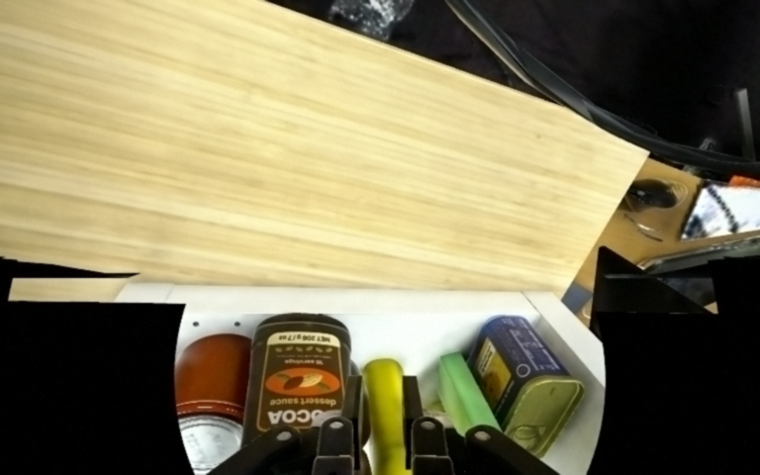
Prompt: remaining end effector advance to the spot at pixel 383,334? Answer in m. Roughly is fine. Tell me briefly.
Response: Around 0.15 meters to go.

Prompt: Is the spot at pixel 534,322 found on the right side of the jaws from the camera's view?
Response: yes

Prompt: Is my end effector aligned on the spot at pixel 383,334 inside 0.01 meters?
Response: no

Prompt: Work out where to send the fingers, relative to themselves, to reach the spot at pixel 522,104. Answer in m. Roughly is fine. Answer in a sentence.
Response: Move 0.11 meters to the right, 0.17 meters up and 0.14 meters forward.

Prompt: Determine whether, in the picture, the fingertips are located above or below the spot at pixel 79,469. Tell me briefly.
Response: In the picture, the fingertips are above the spot at pixel 79,469.

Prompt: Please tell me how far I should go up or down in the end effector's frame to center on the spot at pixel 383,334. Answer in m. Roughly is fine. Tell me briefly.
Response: It's 0.03 meters down.

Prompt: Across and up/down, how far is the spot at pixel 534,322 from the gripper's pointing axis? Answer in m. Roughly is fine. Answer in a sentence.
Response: The gripper should go 0.15 meters to the right and 0.03 meters down.

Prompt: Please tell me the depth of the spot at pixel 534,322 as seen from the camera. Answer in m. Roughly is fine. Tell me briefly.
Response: That's 0.36 meters.

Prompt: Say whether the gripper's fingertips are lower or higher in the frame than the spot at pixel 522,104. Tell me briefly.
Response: In the frame, the gripper's fingertips appear lower than the spot at pixel 522,104.

